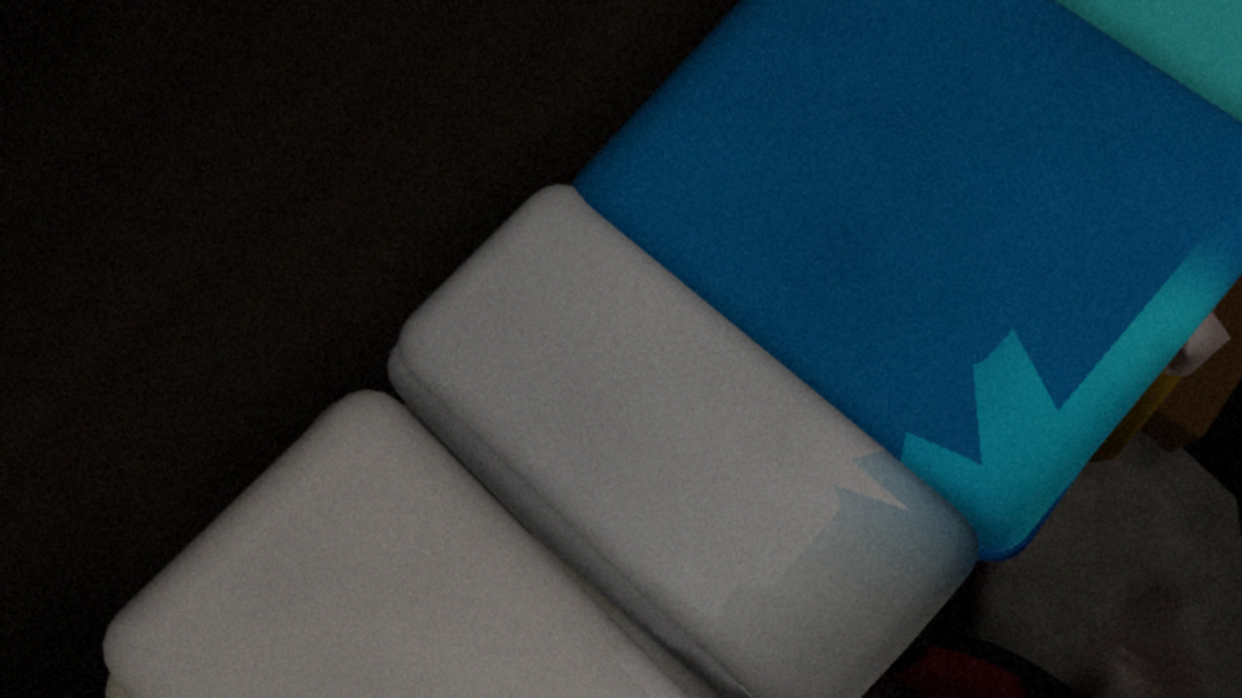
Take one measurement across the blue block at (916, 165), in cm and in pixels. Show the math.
Real size ≈ 19.3 cm
Edge pixels: (734, 5), (1156, 376)
Size in the image = sqrt((1156 - 734)^2 + (376 - 5)^2) = 562 px
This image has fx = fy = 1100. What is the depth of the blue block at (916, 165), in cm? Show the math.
Depth = focal length * real size / size in the image = 1100 * 19.3 / 562 = 37.8 cm
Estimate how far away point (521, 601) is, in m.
0.34
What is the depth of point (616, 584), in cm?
37.4
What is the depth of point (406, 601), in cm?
33.7
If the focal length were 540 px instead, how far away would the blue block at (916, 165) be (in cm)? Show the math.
Depth = focal length * real size / size in the image = 540 * 19.3 / 562 = 18.5 cm
